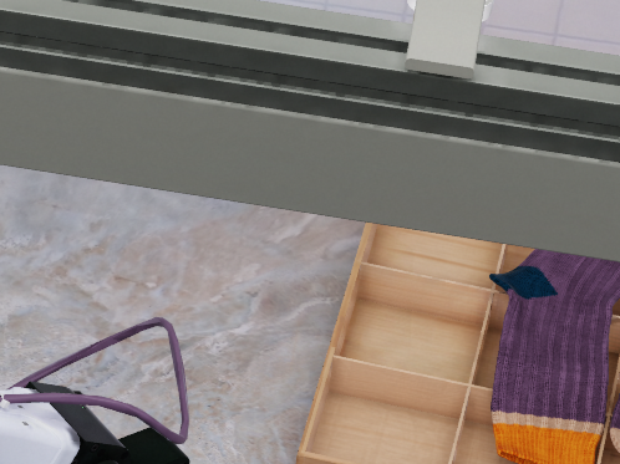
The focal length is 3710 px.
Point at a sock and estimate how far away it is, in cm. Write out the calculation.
Position in the image: (559, 436)
Edge pixels: (498, 356), (608, 369)
Apparent size = sqrt((608 - 498)**2 + (369 - 356)**2) = 111 px
Physical size ~ 8.5 cm
Depth = focal length * physical size / apparent size = 3710 * 8.5 / 111 = 284.1 cm
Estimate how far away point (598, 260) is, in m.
2.970
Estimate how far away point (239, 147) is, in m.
1.765
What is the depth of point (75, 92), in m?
1.759
